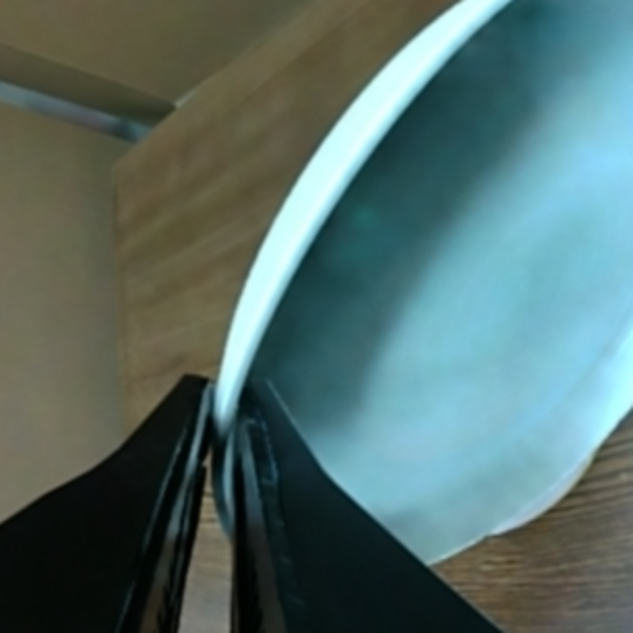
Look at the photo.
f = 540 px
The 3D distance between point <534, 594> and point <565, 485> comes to 0.073 meters.
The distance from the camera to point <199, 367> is 0.452 meters.
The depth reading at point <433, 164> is 0.095 meters.
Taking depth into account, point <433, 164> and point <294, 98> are 0.340 meters apart.
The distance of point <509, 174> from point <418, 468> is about 0.094 meters.
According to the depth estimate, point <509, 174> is 0.107 meters from the camera.
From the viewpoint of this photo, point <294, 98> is 0.400 meters away.
